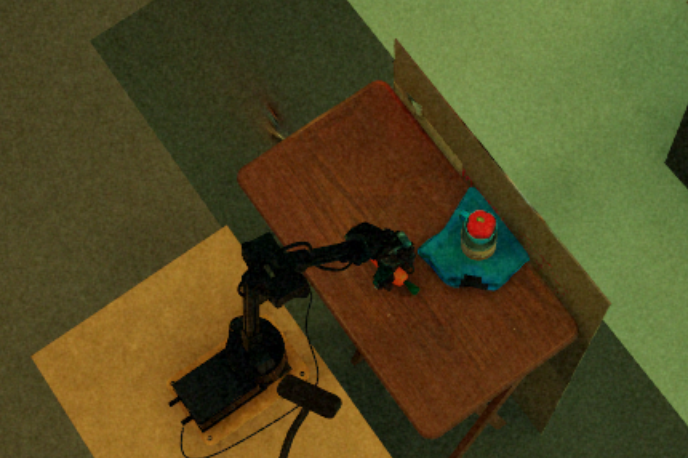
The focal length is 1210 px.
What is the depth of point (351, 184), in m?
2.200
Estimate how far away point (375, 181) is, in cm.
219.9
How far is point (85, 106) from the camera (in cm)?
306.1
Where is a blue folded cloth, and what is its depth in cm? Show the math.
Location: (456, 268)
Opposite edges: (448, 222), (505, 283)
Size in the image = √((505 − 448)² + (283 − 222)²) = 83 px
Real size ≈ 15.2 cm
Depth = focal length × real size / size in the image = 1210 × 15.2 / 83 = 221.6 cm
